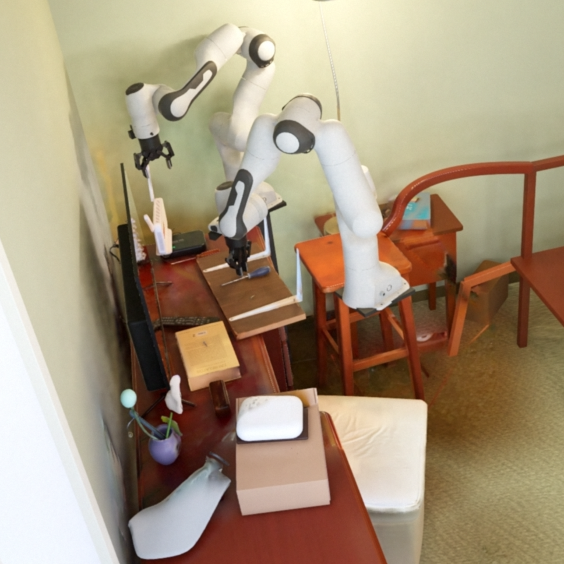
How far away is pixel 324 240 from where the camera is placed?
10.377 ft

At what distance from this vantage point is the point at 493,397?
3.39 m

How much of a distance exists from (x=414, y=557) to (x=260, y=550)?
85.5 centimetres

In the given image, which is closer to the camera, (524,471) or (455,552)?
(455,552)

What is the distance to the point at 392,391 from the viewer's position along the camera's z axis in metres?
3.48

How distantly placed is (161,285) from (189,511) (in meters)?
1.08

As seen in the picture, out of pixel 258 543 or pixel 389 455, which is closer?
pixel 258 543

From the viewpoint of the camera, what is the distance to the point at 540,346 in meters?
3.64

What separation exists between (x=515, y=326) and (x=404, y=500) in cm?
158.3

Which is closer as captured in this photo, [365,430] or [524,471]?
[365,430]

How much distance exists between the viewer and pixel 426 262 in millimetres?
3464

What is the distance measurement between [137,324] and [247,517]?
59.3 cm

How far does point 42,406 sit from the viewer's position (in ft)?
4.56

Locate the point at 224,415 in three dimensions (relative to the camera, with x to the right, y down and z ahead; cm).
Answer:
(-16.1, 37.3, 231.2)

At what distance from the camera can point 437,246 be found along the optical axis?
11.257 ft

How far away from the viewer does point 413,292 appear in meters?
2.69

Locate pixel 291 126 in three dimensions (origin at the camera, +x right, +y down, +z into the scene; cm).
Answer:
(2.5, -43.1, 227.3)
